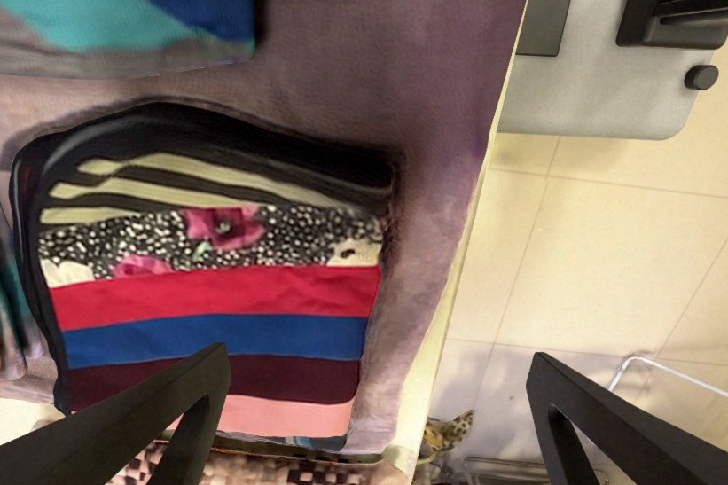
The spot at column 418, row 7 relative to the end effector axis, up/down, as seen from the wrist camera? Up: 103 mm.
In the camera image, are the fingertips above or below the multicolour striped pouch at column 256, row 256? Below.
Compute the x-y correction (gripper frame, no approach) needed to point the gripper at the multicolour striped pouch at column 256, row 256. Left: 78 mm, down: 30 mm.
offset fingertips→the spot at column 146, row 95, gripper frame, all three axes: Left: 131 mm, up: 62 mm, forward: 142 mm.
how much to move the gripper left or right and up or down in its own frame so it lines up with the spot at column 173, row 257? Left: 129 mm, down: 30 mm.
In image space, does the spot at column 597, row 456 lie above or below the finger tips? Below.
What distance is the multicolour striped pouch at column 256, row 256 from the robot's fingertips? Approx. 151 mm.
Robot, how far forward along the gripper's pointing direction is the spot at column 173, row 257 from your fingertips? Approx. 125 mm.
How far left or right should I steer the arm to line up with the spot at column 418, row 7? Right: 18 mm.
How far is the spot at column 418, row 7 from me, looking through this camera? Approx. 194 mm.
